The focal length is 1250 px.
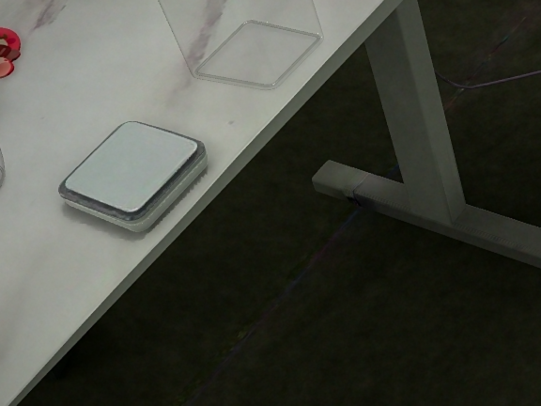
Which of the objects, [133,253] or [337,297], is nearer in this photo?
[133,253]

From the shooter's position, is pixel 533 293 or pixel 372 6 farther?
pixel 533 293

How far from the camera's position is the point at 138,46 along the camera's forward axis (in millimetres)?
1407

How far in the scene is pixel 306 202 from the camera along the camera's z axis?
2230mm

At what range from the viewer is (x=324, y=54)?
4.252 feet

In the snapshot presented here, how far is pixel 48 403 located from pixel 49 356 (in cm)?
99.7

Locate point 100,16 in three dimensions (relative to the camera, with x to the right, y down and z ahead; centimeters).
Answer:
(-20.1, -22.1, 147.7)

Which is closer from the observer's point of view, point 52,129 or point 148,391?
point 52,129

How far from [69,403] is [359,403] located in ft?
1.61

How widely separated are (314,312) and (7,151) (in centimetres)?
82.0

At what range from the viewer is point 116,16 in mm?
1467

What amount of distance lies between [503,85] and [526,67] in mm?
61

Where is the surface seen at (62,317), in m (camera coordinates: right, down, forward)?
(-0.187, 0.103, 1.118)

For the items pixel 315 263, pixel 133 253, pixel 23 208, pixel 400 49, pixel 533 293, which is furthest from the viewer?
pixel 315 263

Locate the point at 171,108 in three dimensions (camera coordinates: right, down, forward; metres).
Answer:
(-0.104, -0.099, 1.303)

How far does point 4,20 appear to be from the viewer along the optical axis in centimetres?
153.4

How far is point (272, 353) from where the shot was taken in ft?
6.54

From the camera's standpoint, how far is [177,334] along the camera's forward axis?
6.832ft

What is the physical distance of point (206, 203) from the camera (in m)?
1.21

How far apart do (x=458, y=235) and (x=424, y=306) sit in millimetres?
145

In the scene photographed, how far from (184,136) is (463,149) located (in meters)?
1.08

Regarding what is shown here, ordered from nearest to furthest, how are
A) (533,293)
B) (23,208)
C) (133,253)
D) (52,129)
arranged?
(133,253), (23,208), (52,129), (533,293)

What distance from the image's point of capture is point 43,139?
52.22 inches
